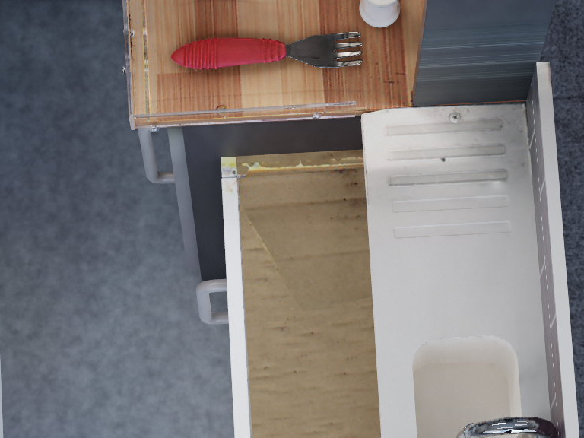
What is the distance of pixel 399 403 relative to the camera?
224.2 cm

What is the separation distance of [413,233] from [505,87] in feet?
0.408

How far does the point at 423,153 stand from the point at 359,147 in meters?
0.128

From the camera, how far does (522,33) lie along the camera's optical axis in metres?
2.135

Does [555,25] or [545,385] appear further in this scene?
[555,25]

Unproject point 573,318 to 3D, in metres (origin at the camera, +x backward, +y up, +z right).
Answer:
(-2.832, -0.090, 0.255)

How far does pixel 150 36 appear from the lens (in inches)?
90.88

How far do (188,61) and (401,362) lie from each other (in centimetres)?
27.1

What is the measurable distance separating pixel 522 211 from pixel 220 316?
36.5cm

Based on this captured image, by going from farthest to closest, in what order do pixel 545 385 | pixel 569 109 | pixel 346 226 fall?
1. pixel 569 109
2. pixel 346 226
3. pixel 545 385

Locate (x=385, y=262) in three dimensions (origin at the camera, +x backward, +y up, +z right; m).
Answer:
(-2.267, -0.032, 0.068)

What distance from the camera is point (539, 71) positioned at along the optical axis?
2.198 metres

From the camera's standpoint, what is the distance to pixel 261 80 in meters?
2.300

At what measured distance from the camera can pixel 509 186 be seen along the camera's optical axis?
2281 mm

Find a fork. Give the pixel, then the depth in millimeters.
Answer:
(211, 52), 2291 millimeters

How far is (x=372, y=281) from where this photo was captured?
7.426ft

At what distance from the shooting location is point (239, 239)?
2.395m

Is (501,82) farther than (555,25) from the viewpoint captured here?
No
